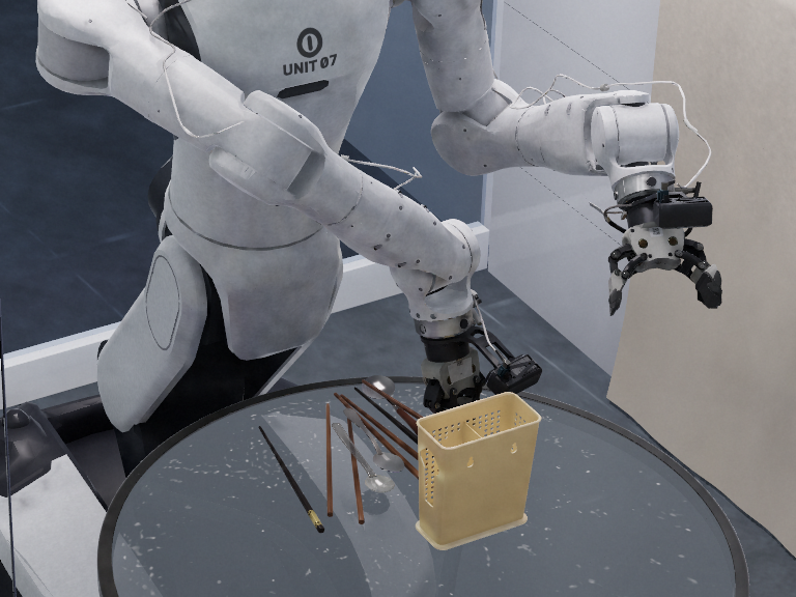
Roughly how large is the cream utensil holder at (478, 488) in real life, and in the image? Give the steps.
Actual span: about 17.5 cm
Opposite edges: (477, 539), (479, 400)
Span in pixels = sqrt((479 - 477)^2 + (539 - 400)^2) = 139 px
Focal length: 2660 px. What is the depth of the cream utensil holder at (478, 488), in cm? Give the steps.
Depth = focal length * actual span / span in pixels = 2660 * 17.5 / 139 = 334.9 cm
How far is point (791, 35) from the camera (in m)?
4.164
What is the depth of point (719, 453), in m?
4.613
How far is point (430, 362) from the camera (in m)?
3.411
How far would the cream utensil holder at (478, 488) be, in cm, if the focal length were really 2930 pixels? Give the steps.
Depth = focal length * actual span / span in pixels = 2930 * 17.5 / 139 = 368.9 cm
